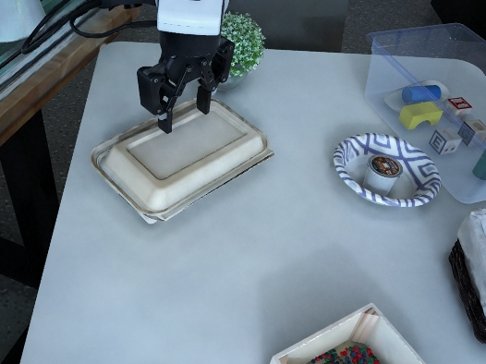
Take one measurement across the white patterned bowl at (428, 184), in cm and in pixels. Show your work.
Real span ≈ 14.9 cm
Edge pixels: (334, 153), (439, 188)
Span in the image = √((439 - 334)² + (188 - 153)²) = 111 px
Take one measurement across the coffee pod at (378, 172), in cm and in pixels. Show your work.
Real span ≈ 4.1 cm
Edge pixels: (367, 167), (394, 181)
Span in the image = √((394 - 367)² + (181 - 167)²) = 30 px
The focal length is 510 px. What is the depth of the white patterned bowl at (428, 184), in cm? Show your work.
Distance from the camera = focal length × real span / span in the image = 510 × 14.9 / 111 = 68.5 cm
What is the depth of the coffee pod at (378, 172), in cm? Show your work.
Distance from the camera = focal length × real span / span in the image = 510 × 4.1 / 30 = 69.7 cm
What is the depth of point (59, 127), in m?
1.934
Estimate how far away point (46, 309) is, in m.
0.583
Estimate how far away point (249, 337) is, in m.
0.571
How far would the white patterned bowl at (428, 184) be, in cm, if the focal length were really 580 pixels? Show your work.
Distance from the camera = focal length × real span / span in the image = 580 × 14.9 / 111 = 77.9 cm
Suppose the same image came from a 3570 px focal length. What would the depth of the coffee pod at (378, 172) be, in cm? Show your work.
Distance from the camera = focal length × real span / span in the image = 3570 × 4.1 / 30 = 487.9 cm
